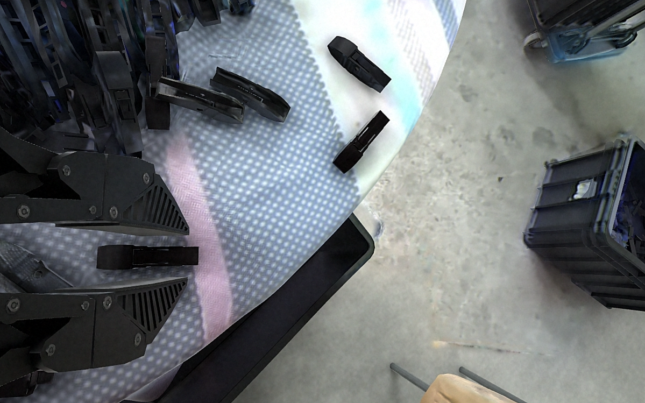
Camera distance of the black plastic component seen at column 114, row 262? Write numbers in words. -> Twenty centimetres
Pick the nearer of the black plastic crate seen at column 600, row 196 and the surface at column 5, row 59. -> The surface at column 5, row 59
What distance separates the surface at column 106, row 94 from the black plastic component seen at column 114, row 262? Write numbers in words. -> Nine centimetres
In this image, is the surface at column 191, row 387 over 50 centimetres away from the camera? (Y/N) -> Y
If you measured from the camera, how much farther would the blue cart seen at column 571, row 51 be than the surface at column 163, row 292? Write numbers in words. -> One hundred twenty-eight centimetres
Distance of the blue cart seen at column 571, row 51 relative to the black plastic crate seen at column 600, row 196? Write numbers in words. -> Sixty-four centimetres
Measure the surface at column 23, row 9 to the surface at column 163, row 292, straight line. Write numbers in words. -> Sixteen centimetres
